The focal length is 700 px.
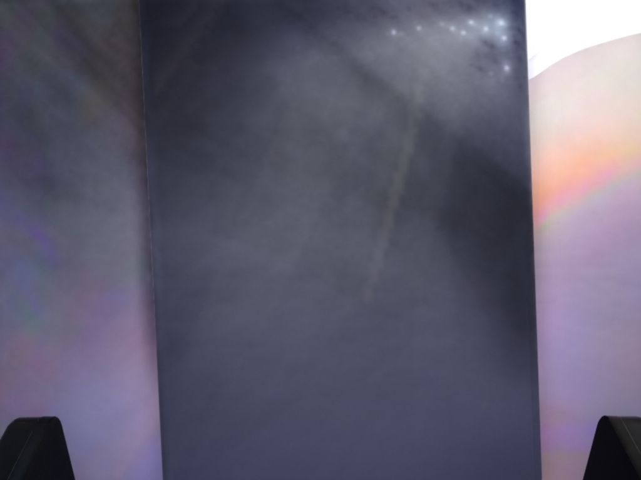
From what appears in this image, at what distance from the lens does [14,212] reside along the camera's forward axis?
166 mm

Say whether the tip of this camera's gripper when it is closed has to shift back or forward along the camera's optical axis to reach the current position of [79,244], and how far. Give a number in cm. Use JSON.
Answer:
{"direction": "forward", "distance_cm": 4.0}

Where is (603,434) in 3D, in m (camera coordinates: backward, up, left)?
(-0.109, -0.030, -0.044)

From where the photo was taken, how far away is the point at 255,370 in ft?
0.467

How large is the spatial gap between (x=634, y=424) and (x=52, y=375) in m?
0.131

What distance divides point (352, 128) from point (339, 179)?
0.011 meters

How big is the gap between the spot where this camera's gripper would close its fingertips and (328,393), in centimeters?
1.6

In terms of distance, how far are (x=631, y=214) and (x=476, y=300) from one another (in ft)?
0.152

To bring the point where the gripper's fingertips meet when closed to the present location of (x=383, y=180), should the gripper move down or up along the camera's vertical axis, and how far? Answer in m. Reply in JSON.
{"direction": "up", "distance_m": 0.041}

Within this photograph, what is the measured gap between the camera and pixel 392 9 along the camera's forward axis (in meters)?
0.140

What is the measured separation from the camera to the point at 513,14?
0.141 metres

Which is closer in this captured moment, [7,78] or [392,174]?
[392,174]

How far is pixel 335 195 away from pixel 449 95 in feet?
0.100

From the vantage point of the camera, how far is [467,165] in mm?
142

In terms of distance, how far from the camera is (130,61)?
0.532 feet

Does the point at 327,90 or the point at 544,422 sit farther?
the point at 544,422

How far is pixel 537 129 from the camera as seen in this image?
16.6 cm

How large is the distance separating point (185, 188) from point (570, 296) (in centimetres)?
9.2

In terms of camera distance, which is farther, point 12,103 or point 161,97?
point 12,103

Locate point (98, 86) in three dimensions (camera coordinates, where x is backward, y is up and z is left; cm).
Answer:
(-16.3, 3.6, 5.2)

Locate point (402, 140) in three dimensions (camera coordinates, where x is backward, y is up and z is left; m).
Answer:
(-0.141, 0.020, -0.016)

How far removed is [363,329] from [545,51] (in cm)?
8.0

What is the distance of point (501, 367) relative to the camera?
14.3cm

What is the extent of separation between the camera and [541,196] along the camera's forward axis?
0.530ft

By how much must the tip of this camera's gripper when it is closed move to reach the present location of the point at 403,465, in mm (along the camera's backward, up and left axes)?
(-17, -17, -16)
